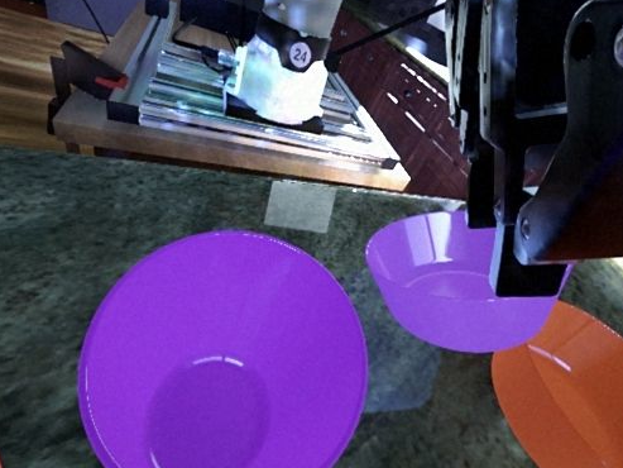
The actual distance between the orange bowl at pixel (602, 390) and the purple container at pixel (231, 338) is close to 27 cm.
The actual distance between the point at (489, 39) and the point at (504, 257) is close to 7 cm.
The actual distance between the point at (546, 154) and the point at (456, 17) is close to 8 cm.
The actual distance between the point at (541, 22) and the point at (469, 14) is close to 4 cm.
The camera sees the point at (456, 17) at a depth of 11 cm.
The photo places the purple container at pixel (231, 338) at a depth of 16 cm.
